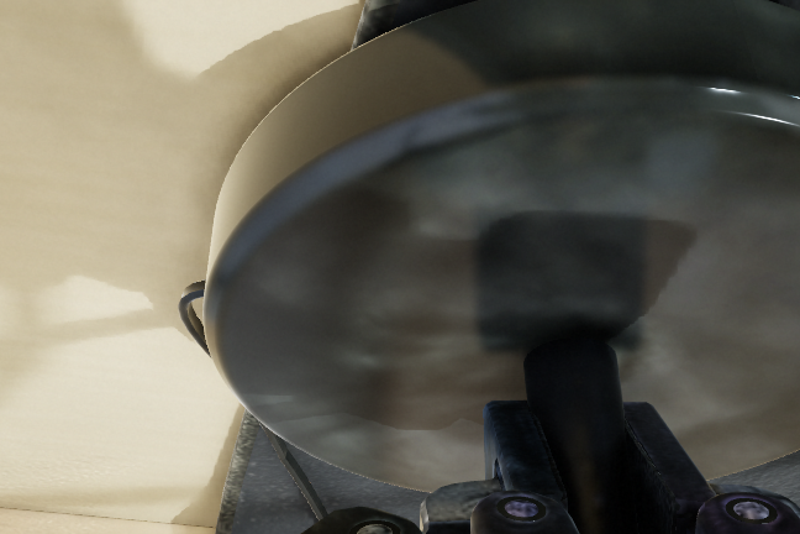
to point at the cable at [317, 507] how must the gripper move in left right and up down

47 mm to the left / 51 mm down

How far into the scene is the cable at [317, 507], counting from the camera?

approx. 260 mm

